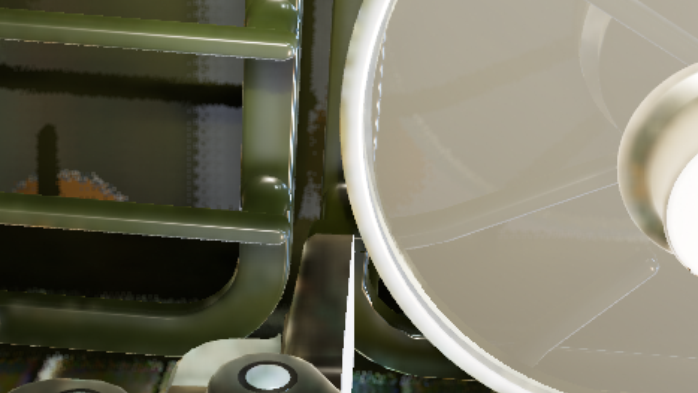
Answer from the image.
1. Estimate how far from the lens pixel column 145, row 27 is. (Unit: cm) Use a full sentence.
Pixel column 145, row 27 appears at a camera distance of 31.5 centimetres.
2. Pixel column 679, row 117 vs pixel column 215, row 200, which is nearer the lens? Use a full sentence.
In this photo, of pixel column 679, row 117 and pixel column 215, row 200, the one closer to the camera is pixel column 679, row 117.
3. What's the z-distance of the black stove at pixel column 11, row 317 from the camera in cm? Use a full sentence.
Looking through the camera, the black stove at pixel column 11, row 317 is about 38.5 centimetres away.
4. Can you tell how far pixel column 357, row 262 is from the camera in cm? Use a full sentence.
The camera is separated from pixel column 357, row 262 by 36.9 centimetres.
